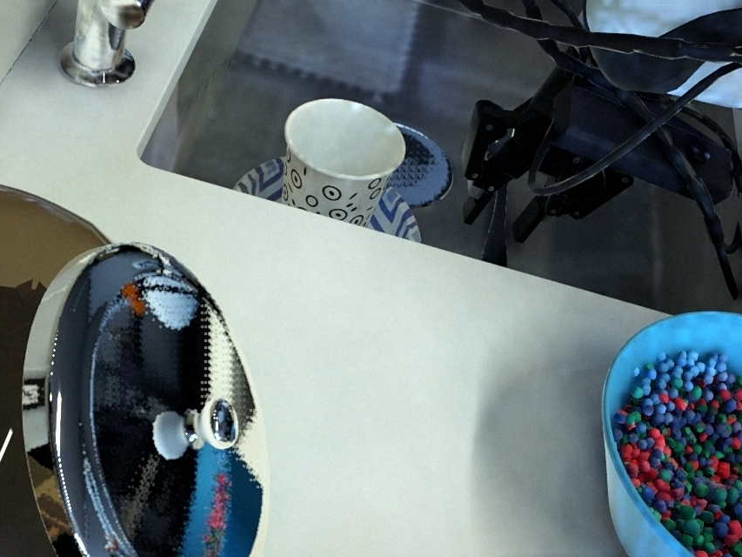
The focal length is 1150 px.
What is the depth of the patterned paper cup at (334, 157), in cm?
80.2
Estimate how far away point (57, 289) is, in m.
0.340
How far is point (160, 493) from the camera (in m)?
0.343
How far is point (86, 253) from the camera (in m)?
0.360
